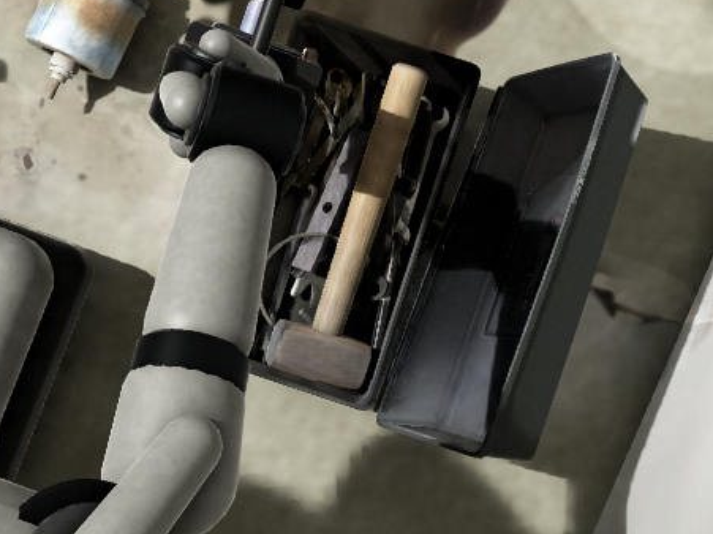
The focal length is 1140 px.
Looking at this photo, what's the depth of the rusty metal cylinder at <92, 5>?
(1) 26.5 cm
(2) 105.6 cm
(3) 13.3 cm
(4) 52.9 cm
2
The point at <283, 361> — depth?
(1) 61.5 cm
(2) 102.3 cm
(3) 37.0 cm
2
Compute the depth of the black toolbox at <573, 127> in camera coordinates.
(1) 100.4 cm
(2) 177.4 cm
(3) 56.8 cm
1
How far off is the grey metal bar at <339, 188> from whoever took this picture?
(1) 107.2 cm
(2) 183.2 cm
1
